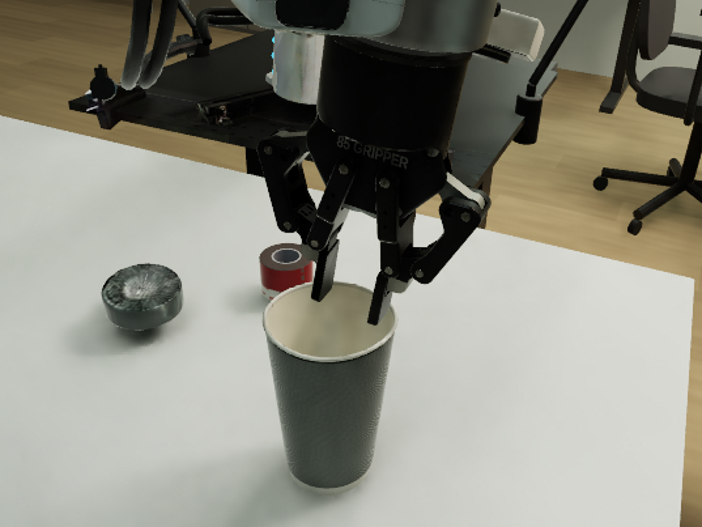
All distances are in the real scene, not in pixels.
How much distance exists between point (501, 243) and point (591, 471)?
0.35 meters

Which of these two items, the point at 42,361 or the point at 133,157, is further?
the point at 133,157

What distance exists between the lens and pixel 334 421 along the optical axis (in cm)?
46.1

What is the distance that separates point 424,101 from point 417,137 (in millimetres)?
20

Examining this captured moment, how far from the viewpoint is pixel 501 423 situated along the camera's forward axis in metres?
0.57

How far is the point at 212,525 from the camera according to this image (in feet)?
1.61

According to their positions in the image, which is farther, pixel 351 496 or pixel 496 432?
pixel 496 432

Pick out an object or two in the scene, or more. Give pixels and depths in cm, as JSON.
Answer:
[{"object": "grey paper cup", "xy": [311, 374], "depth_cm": 43.7}]

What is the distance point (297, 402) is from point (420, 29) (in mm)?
255

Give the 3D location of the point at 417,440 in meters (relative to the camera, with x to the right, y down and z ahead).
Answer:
(0.054, 0.140, 0.554)

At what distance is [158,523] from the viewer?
0.49m

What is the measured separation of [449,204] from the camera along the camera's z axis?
14.57 inches

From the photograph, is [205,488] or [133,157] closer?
[205,488]

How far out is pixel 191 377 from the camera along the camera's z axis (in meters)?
0.62

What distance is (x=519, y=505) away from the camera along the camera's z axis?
0.50 meters

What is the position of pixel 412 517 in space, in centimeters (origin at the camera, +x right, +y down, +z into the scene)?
(4.4, 17.7, 49.3)

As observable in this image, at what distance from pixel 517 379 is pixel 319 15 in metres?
0.41

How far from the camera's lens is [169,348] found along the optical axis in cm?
65.2
